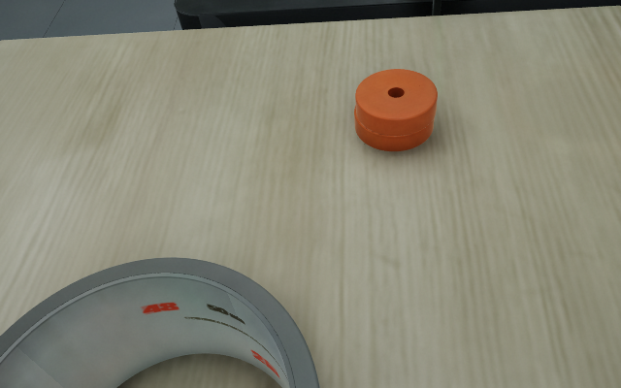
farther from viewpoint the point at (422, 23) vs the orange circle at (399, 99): The point at (422, 23)
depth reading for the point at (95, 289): 0.149 m
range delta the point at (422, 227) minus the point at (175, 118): -0.062 m
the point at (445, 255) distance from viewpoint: 0.203 m
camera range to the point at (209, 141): 0.260 m
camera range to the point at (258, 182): 0.238 m
